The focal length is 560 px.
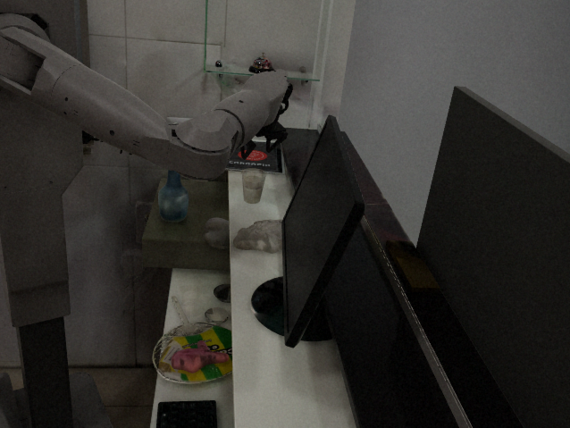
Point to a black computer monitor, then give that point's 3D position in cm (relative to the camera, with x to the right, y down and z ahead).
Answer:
(291, 308), at (1.2, 16.8, 99.7)

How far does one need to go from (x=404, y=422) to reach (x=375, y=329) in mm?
223

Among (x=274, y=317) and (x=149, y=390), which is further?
(x=149, y=390)

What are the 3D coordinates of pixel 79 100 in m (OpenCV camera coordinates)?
(-0.390, -0.215, 1.060)

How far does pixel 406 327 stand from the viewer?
1.06 meters

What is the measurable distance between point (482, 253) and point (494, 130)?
0.22 m

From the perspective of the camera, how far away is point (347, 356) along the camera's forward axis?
0.97 meters

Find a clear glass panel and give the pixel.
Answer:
[291,76]

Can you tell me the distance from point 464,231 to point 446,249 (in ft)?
0.29

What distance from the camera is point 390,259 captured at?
129.1 cm

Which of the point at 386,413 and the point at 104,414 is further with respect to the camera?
the point at 104,414

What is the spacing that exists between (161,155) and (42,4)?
509 mm

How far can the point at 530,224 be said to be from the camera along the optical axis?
88.5cm

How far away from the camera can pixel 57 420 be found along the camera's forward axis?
1804 millimetres

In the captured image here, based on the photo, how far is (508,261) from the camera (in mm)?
942

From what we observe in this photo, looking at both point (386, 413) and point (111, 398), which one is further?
point (111, 398)

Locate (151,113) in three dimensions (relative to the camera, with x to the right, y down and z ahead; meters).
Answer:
(-0.253, -0.191, 1.062)

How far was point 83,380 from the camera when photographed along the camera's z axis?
2110 mm

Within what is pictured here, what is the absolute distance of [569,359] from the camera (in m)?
0.78

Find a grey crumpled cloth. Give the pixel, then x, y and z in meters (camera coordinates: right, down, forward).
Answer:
[272,244], at (-0.032, 0.074, 1.371)
